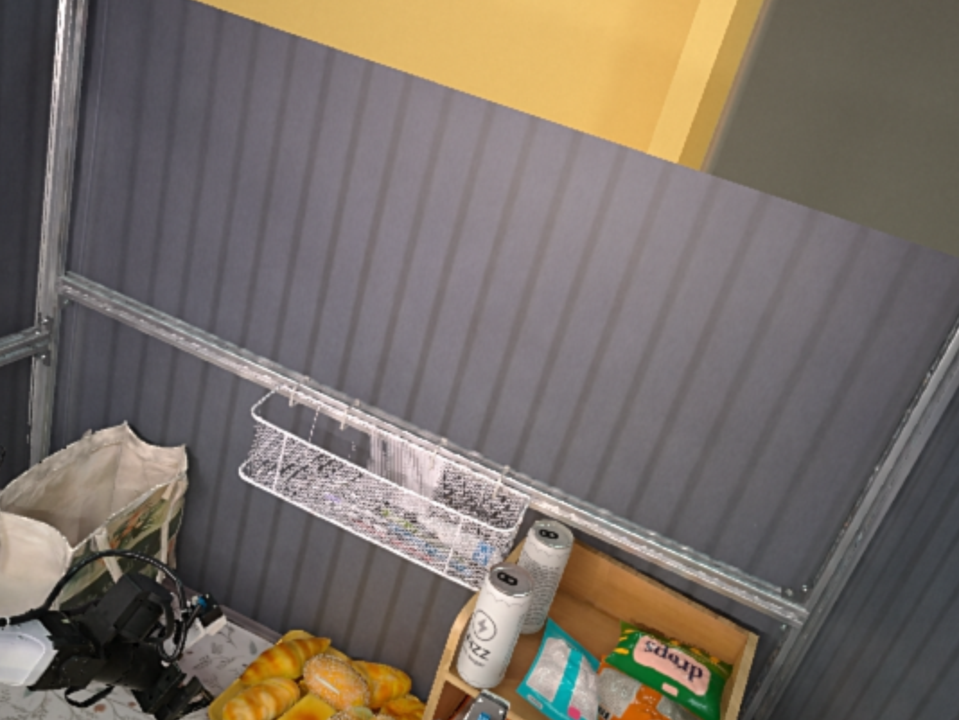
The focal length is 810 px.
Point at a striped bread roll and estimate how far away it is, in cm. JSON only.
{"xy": [279, 692], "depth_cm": 118.5}
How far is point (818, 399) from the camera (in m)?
0.984
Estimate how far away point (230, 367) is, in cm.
121.0
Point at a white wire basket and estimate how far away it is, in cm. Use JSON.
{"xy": [428, 476], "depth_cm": 113.9}
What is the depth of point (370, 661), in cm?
134.5
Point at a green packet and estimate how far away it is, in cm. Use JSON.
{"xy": [670, 677], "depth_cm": 98.2}
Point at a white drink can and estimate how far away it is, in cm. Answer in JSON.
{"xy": [487, 649], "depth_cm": 92.1}
